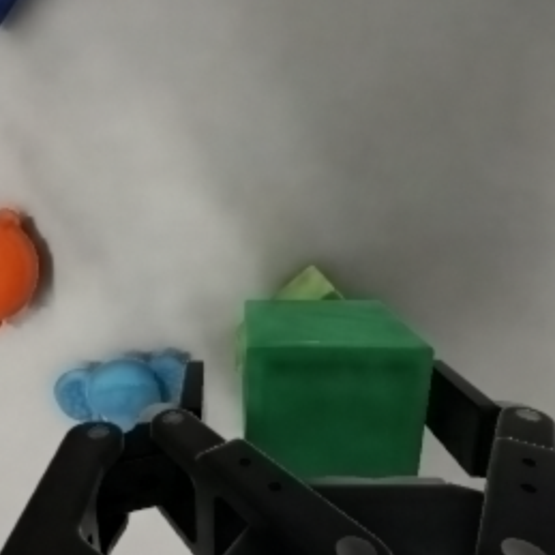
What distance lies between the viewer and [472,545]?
0.081 meters

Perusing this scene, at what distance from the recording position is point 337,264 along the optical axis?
24.1 cm

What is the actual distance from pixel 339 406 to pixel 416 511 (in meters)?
0.051

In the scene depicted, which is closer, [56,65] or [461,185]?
[56,65]

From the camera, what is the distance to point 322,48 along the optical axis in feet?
0.713

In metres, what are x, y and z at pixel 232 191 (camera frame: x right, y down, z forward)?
(-0.026, -0.043, 0.226)

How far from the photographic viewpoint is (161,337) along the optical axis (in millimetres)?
238

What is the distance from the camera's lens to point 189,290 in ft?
0.768

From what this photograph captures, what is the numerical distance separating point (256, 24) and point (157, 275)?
12.8cm

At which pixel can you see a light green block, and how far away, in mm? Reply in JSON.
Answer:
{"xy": [303, 290], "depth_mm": 213}

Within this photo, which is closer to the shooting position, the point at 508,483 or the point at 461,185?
the point at 508,483

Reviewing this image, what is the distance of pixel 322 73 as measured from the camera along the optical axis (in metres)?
0.220

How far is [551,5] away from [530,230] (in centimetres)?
9.9

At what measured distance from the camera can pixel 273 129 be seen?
0.222 m

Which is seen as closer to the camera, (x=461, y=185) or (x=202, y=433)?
(x=202, y=433)

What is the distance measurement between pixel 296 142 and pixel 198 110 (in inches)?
1.99

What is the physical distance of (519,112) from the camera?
235 millimetres

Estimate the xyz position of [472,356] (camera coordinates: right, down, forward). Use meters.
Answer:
(0.101, 0.044, 0.260)
